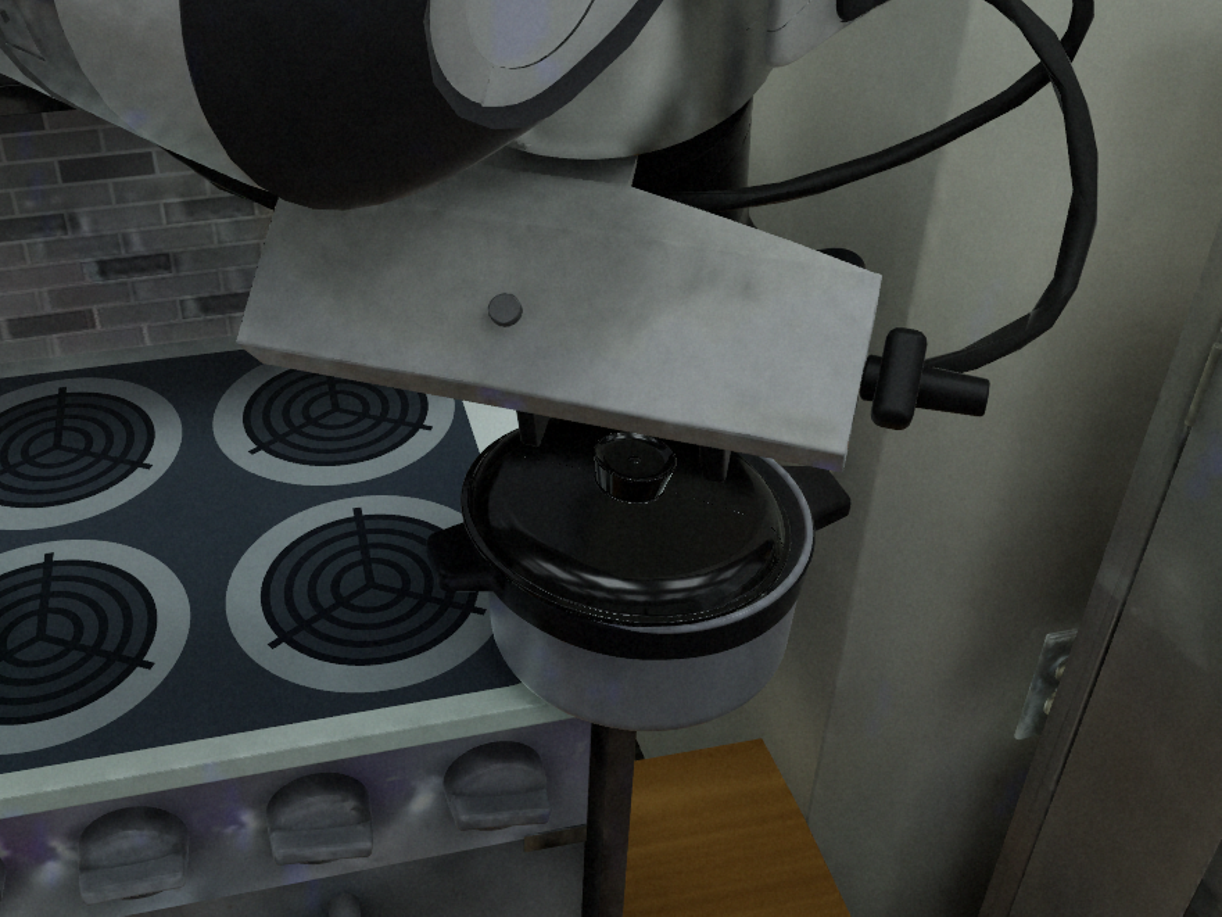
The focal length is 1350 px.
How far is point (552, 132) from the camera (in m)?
0.299
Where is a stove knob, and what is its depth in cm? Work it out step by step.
Pixel: (310, 805)
Edge pixels: (266, 822), (371, 814)
Size in the image = √((371 - 266)² + (822 - 814)²) = 105 px
Actual size ≈ 4.1 cm
Depth = focal length · actual size / size in the image = 1350 · 4.1 / 105 = 52.7 cm
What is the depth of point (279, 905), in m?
0.574
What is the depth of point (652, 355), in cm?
27.6
